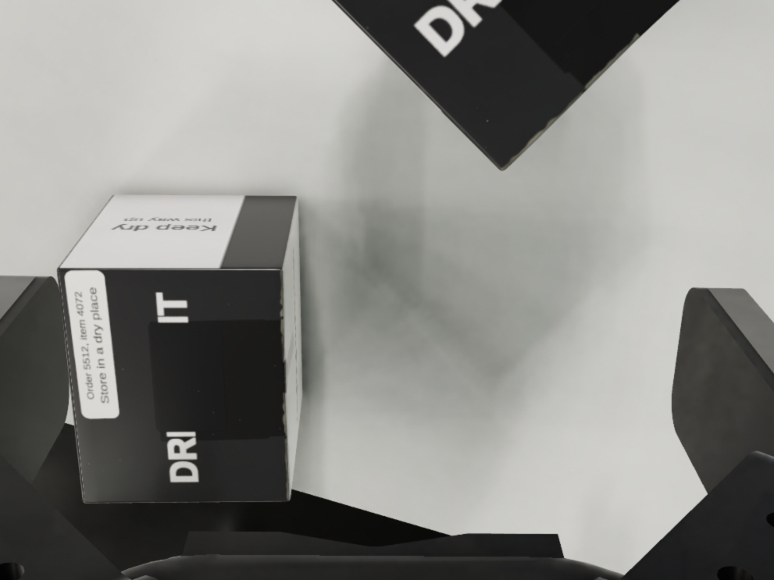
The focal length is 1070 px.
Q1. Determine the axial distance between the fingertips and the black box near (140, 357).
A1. Along where the gripper points, the separation between its tips and the black box near (140, 357) is 6.8cm.

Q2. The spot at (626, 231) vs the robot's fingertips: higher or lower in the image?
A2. In the image, the spot at (626, 231) appears higher than the robot's fingertips.

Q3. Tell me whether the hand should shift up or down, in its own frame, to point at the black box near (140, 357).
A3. To aim directly at the black box near (140, 357), the end effector must shift, in its own frame, down.

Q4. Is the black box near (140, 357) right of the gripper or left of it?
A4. Relative to my fingers, the black box near (140, 357) is on my left.

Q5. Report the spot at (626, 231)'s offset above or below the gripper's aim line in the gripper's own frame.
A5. The TCP, moving up or down in the gripper's own frame to center on the spot at (626, 231), needs to go 2.8cm down.

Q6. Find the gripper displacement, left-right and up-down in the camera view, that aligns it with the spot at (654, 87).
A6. To point right at the spot at (654, 87), I need to shift 7.0cm right and 1.0cm up.

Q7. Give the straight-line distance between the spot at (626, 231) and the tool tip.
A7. The separation between the fingertips and the spot at (626, 231) measures 14.2cm.

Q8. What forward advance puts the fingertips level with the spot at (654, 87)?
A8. The spot at (654, 87) lies ahead of the gripper tips, along the gripper axis, by 12.4cm.

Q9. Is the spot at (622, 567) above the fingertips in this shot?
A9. No.

